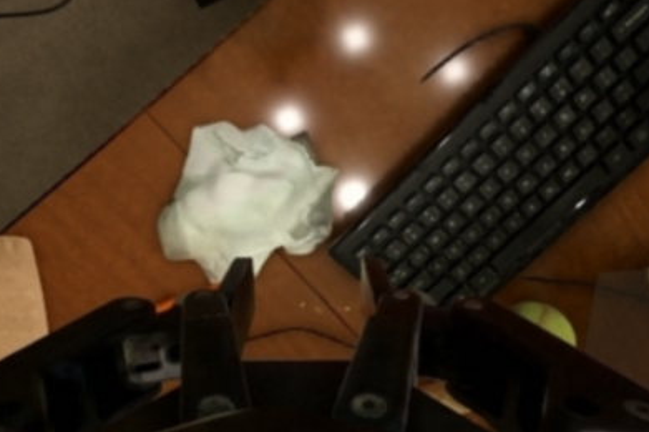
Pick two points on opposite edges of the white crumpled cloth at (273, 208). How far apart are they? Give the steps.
True size ≈ 13.1 cm
Edge pixels: (172, 198), (333, 215)
Size in pixels = √((333 - 172)² + (215 - 198)²) = 162 px
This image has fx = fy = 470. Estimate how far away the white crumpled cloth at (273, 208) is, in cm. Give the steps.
Distance from the camera = focal length × true size / size in pixels = 470 × 13.1 / 162 = 38.0 cm
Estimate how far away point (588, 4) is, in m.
0.34
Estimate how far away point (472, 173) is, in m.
0.37
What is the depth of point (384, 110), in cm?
37.3
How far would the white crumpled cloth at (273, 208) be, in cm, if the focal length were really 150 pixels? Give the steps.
Distance from the camera = focal length × true size / size in pixels = 150 × 13.1 / 162 = 12.1 cm
